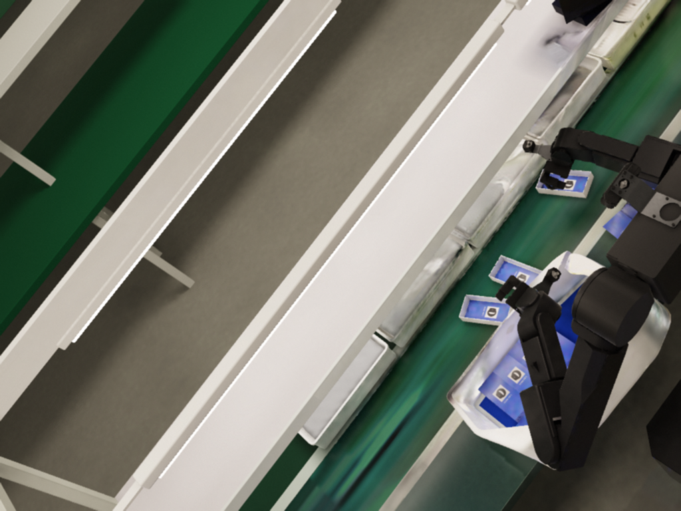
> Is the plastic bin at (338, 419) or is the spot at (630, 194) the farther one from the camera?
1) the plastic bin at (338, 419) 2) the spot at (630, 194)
1
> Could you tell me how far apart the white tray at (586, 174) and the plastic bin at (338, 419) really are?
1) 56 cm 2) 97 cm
2
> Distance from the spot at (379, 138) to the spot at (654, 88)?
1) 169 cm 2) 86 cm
1
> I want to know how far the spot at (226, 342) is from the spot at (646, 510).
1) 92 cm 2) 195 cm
2
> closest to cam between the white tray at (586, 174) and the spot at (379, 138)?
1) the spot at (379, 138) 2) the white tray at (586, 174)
2
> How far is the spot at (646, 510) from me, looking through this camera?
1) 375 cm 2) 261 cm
2
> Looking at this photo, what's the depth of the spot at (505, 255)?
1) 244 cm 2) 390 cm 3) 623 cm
1
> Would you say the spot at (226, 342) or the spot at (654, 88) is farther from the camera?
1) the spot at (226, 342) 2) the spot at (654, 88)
1
